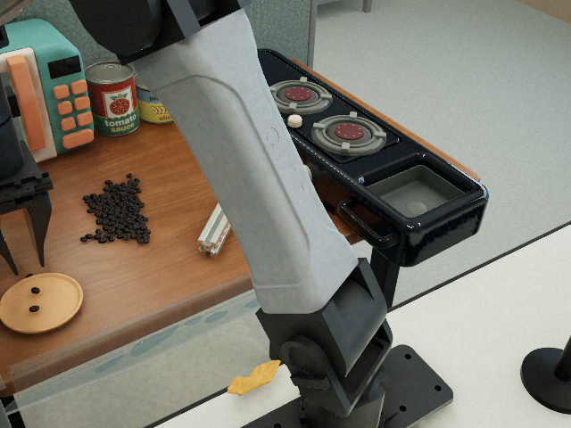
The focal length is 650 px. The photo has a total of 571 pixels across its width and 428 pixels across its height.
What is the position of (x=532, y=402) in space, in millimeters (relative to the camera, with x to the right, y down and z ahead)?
(220, 168, 576)

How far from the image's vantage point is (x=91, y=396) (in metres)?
1.406

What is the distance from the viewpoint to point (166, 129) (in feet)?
2.999

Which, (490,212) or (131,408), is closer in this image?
(131,408)

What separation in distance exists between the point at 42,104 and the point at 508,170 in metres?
1.701

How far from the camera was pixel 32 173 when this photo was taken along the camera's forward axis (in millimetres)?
625

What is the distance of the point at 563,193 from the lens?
205.4 cm

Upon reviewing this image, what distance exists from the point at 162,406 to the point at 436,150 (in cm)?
85.2

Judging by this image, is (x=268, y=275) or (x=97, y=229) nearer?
(x=268, y=275)

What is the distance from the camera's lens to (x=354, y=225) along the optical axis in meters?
0.702

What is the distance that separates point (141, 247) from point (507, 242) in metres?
1.391

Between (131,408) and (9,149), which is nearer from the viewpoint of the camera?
(9,149)

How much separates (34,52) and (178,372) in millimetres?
895

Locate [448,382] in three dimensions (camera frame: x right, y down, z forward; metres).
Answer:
(0.149, 0.154, 0.590)

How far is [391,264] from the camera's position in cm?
99.0

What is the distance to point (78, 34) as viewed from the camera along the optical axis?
88.1 centimetres

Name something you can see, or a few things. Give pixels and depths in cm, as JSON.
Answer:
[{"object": "flat orange scrap", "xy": [267, 371], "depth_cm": 57.8}, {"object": "white grooved rail", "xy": [211, 233], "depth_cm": 71.7}]

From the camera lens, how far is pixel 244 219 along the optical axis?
0.432 m
